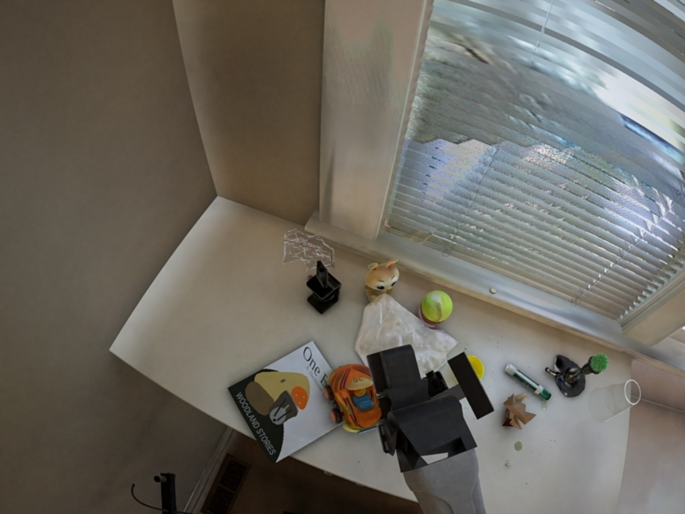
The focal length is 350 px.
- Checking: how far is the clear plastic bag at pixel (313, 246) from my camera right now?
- The depth at the clear plastic bag at pixel (313, 246) is 66.8 cm.
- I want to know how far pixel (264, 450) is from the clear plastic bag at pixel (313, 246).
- The distance separating pixel (264, 450) and the clear plastic bag at pixel (313, 246) is roughly 38.6 cm.
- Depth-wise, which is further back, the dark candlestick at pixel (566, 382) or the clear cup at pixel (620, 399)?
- Of the dark candlestick at pixel (566, 382) and the clear cup at pixel (620, 399), the one sitting further away is the dark candlestick.
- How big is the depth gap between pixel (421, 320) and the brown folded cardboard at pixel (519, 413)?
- Along the viewing axis, pixel (421, 320) lies beyond the brown folded cardboard at pixel (519, 413) by 13.8 cm.
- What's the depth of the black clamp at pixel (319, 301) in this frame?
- The depth of the black clamp at pixel (319, 301) is 70.3 cm.
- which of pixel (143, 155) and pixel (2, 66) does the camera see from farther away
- Seen from the camera, of pixel (143, 155) and pixel (2, 66) the further one is pixel (143, 155).
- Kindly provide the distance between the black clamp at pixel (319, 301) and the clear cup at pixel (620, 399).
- The direct distance between the black clamp at pixel (319, 301) and the clear cup at pixel (620, 399) works out to 67.4 cm.
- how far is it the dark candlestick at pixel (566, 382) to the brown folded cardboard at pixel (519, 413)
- The distance separating the dark candlestick at pixel (566, 382) and the brown folded cardboard at pixel (519, 413) is roughly 18.5 cm.
